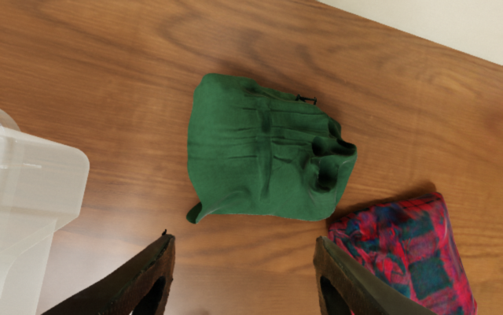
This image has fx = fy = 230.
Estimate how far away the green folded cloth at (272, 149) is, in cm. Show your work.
Real size ≈ 16.1 cm
Opposite edges: (187, 148), (356, 150)
Apparent size = sqrt((356 - 187)^2 + (150 - 148)^2) = 169 px
Distance from the camera = focal length * real size / apparent size = 230 * 16.1 / 169 = 21.9 cm
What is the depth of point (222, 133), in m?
0.221
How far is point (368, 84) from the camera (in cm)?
32.4
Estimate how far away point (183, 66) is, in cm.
27.4
